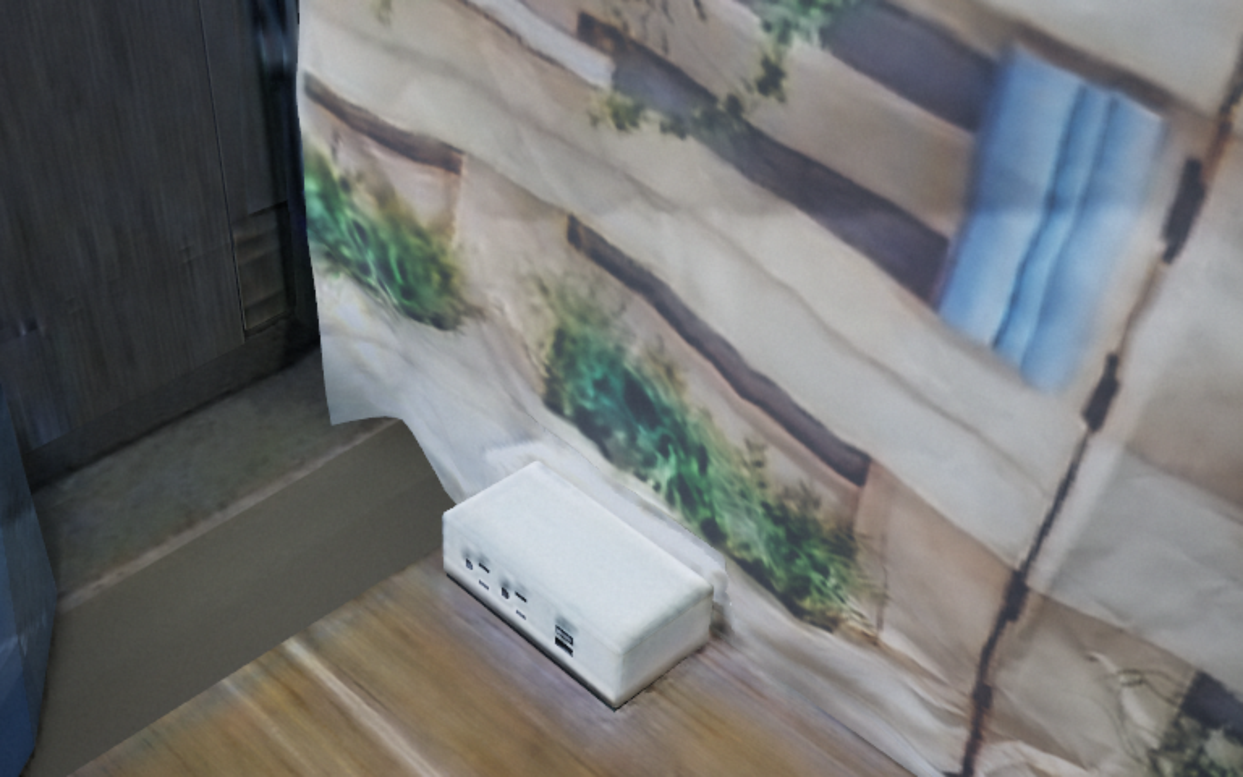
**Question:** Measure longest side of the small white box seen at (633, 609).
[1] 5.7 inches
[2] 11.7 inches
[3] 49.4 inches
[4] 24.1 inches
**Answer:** 1

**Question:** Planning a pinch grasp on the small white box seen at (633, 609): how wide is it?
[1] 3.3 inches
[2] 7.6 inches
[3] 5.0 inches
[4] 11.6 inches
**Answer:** 1

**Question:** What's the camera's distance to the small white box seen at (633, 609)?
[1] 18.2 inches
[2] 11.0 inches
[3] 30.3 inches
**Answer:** 3

